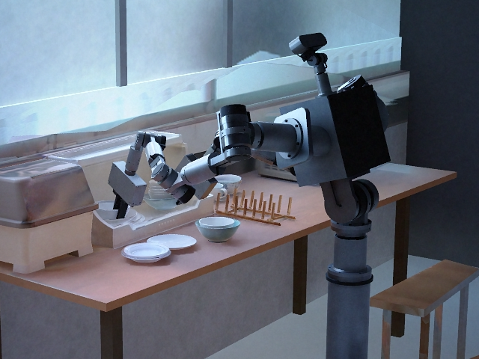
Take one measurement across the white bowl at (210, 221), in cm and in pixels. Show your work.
True size ≈ 11.7 cm
Edge pixels: (199, 222), (234, 222)
Size in pixels = 234 - 199 = 35 px
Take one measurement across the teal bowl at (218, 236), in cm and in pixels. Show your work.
True size ≈ 11.9 cm
Edge pixels: (200, 231), (236, 230)
Size in pixels = √((236 - 200)² + (231 - 230)²) = 36 px
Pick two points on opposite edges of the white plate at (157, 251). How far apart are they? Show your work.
True size ≈ 14.6 cm
Edge pixels: (122, 250), (168, 250)
Size in pixels = 168 - 122 = 46 px
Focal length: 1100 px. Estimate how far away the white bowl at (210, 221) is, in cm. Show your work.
Depth = focal length × true size / size in pixels = 1100 × 11.7 / 35 = 367.7 cm
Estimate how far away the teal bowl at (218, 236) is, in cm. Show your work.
Depth = focal length × true size / size in pixels = 1100 × 11.9 / 36 = 363.6 cm
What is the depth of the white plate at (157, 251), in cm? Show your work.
Depth = focal length × true size / size in pixels = 1100 × 14.6 / 46 = 349.1 cm
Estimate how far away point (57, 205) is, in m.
3.36
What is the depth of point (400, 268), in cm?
477.6
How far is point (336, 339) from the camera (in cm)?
339.3
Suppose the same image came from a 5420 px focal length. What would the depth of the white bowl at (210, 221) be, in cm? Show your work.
Depth = focal length × true size / size in pixels = 5420 × 11.7 / 35 = 1811.8 cm
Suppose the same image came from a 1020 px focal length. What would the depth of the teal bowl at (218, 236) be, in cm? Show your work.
Depth = focal length × true size / size in pixels = 1020 × 11.9 / 36 = 337.2 cm
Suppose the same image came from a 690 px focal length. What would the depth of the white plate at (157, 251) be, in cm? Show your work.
Depth = focal length × true size / size in pixels = 690 × 14.6 / 46 = 219.0 cm
